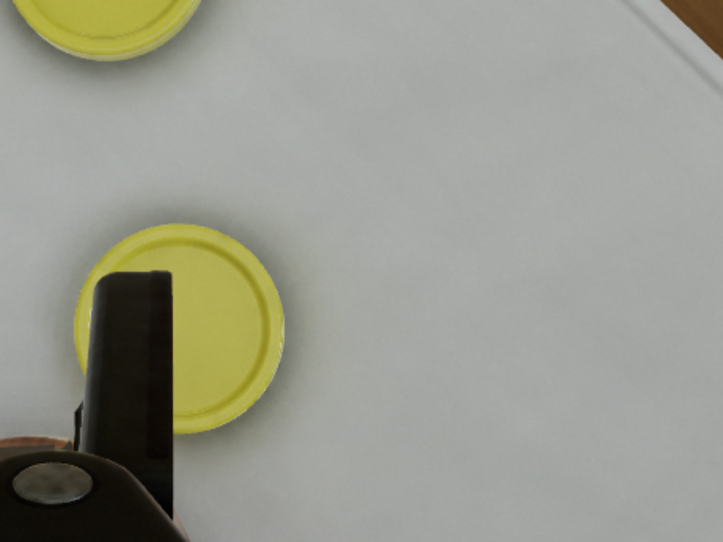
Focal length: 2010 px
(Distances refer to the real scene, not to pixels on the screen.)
distance from the spot at pixel (511,530) to the spot at pixel (697,256): 5.0 cm
sensor-to-spot at pixel (95,402) distance: 14.0 cm
depth of the spot at pixel (354,335): 31.2 cm
the spot at pixel (489,308) to the spot at pixel (29,538) depth separation: 19.7 cm
depth reading for the spot at pixel (697,256): 31.3 cm
the spot at pixel (511,530) depth (from camera): 31.0 cm
the spot at pixel (550,371) z-depth: 31.2 cm
